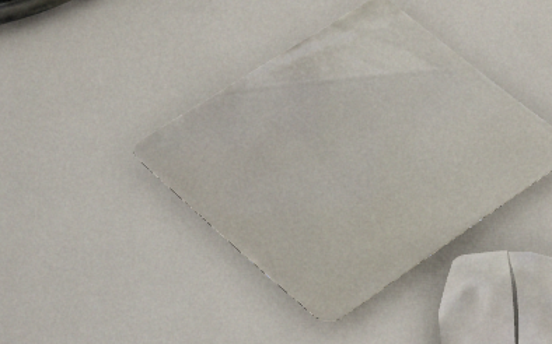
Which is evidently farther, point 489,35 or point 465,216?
point 489,35

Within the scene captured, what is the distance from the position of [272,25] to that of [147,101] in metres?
0.02

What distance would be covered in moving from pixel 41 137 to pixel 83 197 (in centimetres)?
1.3

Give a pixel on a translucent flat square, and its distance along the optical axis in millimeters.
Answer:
(377, 178), 299 millimeters

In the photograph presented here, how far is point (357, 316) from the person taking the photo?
286 mm

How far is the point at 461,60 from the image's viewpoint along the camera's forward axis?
12.39 inches

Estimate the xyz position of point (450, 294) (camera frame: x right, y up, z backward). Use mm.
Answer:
(22, -15, -275)

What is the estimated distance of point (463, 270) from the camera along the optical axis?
0.28 metres

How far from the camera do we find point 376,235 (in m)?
0.29

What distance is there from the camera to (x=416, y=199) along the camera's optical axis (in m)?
0.30

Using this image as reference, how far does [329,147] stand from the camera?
30.3 centimetres

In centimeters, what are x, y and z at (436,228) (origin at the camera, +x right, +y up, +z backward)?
(2.2, -0.8, -29.3)

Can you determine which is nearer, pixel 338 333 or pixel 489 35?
pixel 338 333

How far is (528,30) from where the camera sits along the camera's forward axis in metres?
0.32

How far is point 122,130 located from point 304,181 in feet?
0.09

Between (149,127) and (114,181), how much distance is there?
1.1 centimetres

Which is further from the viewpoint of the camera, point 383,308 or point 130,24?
point 130,24

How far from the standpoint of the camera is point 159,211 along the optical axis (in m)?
0.30
